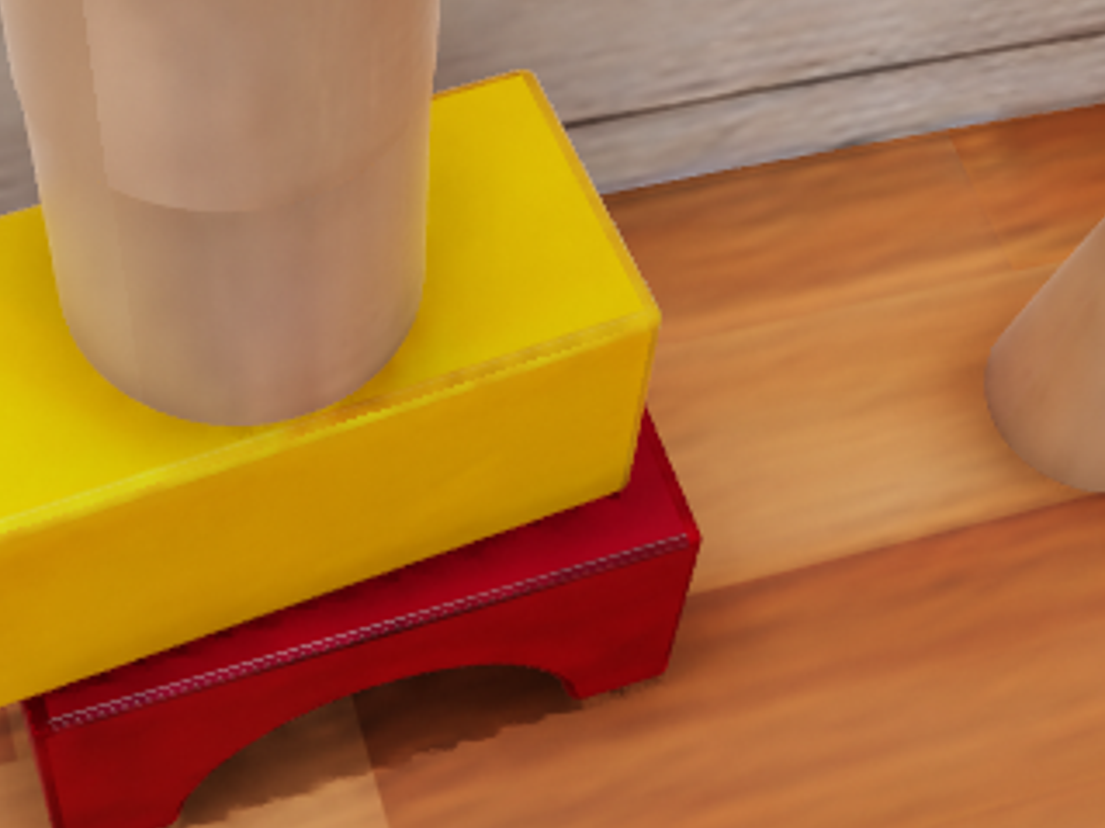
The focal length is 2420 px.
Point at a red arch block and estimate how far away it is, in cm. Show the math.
Position in the image: (611, 559)
Endpoints: (49, 824), (695, 520)
Size in the image = √((695 − 49)² + (824 − 520)²) = 714 px
Physical size ≈ 6.3 cm
Distance from the camera = focal length × physical size / size in the image = 2420 × 6.3 / 714 = 21.4 cm
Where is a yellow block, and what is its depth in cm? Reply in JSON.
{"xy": [36, 576], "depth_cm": 18.5}
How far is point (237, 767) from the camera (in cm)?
23.2
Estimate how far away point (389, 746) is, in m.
0.23
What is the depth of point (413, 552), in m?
0.21
